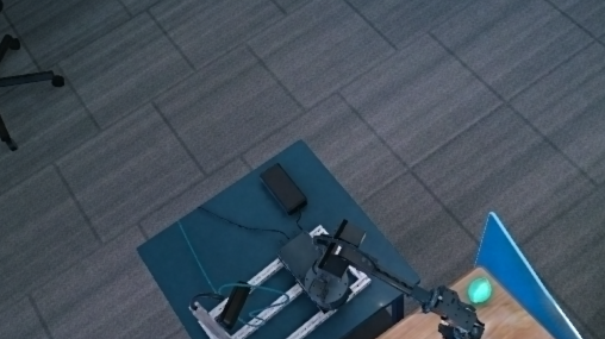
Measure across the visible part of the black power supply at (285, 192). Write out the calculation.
Physical span ≈ 14.2 cm
Edge pixels: (267, 168), (299, 209)
Span in pixels = sqrt((299 - 267)^2 + (209 - 168)^2) = 52 px
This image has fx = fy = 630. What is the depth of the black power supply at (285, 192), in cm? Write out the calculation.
Depth = focal length * physical span / span in pixels = 630 * 14.2 / 52 = 172.0 cm
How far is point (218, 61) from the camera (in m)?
2.860
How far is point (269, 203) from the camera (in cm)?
164.5
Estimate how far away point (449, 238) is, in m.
2.356
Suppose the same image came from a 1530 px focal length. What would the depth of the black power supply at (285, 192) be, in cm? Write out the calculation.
Depth = focal length * physical span / span in pixels = 1530 * 14.2 / 52 = 417.8 cm
